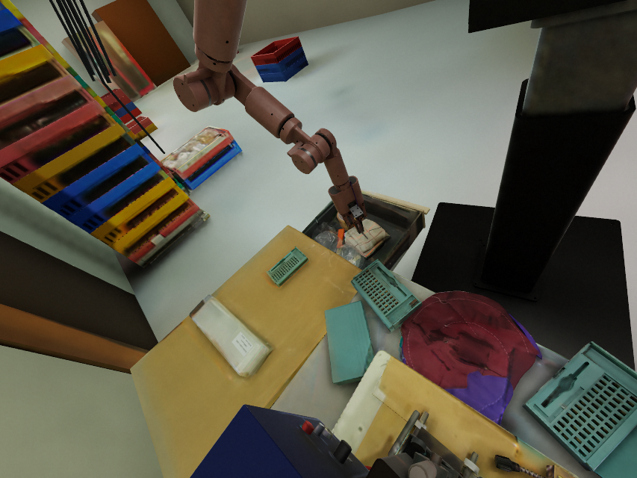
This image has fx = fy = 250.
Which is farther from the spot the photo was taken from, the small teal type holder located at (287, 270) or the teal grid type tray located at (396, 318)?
The small teal type holder.
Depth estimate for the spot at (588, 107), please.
33.1cm.
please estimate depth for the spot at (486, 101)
188.4cm.
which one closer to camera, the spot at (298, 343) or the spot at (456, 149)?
The spot at (298, 343).
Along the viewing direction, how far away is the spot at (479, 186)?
142.2cm.
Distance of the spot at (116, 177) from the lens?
182.7cm.
